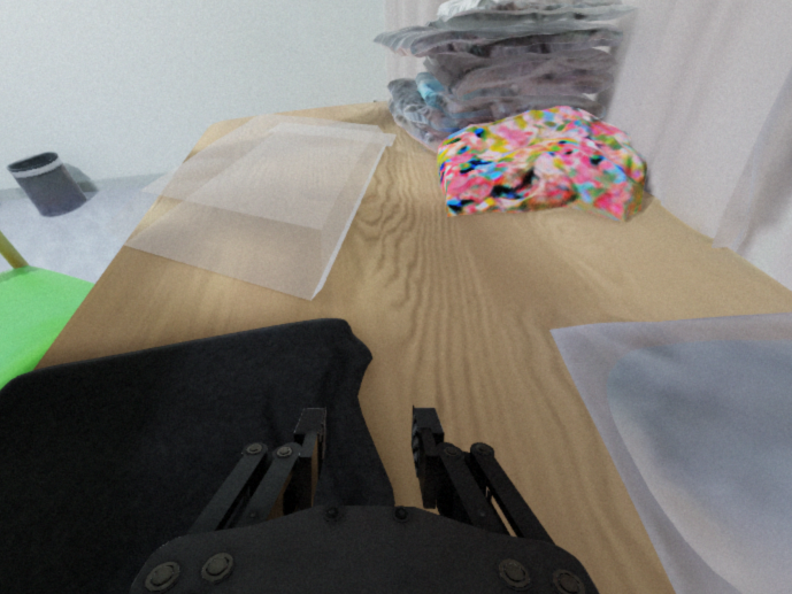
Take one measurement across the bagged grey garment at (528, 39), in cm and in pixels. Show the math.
True span ≈ 32.3 cm
Opposite edges: (377, 44), (624, 37)
Span in pixels = √((624 − 377)² + (44 − 37)²) = 247 px
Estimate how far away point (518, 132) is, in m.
0.45
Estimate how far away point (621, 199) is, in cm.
37.1
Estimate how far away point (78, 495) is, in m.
0.20
